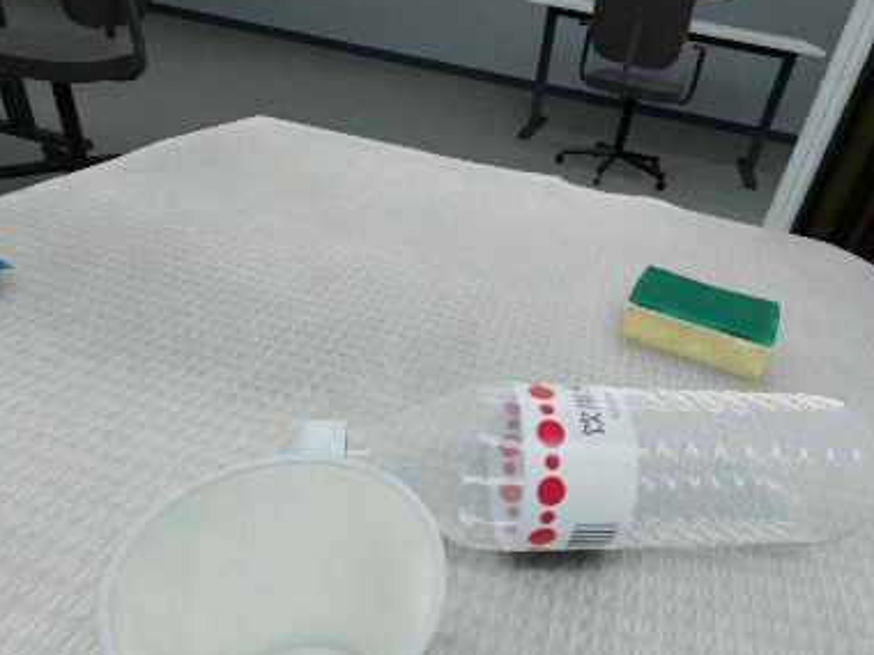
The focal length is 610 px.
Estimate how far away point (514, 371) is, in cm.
35.8
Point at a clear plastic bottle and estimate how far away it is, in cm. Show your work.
Position in the image: (553, 460)
Edge pixels: (612, 386), (612, 548)
Span in pixels = 548 - 386 = 162 px
Physical span ≈ 6.1 cm
Distance from the camera = focal length · physical span / span in pixels = 610 · 6.1 / 162 = 23.0 cm
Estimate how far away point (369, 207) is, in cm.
53.0
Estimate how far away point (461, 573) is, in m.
0.237
